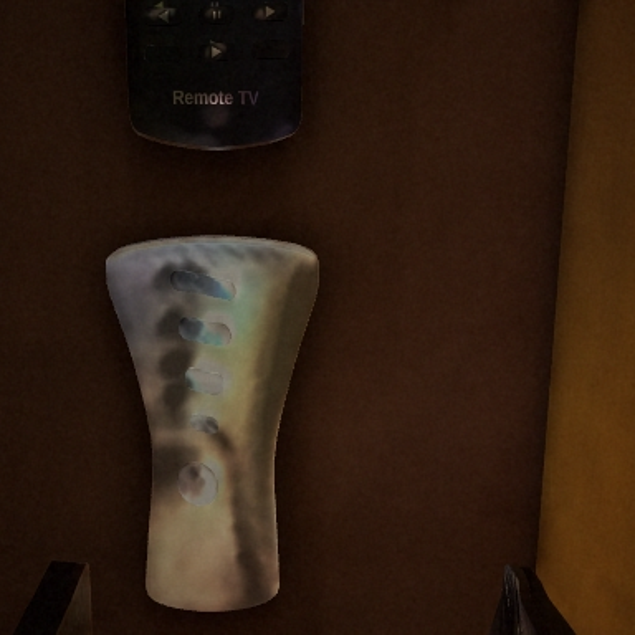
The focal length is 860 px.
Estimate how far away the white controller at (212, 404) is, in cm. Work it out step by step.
True size ≈ 12.0 cm
Opposite edges: (212, 234), (212, 611)
Size in pixels = 611 - 234 = 377 px
Distance = focal length · true size / size in pixels = 860 · 12.0 / 377 = 27.4 cm
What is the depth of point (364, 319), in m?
0.281
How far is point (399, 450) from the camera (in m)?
0.289
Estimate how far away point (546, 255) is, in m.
0.278
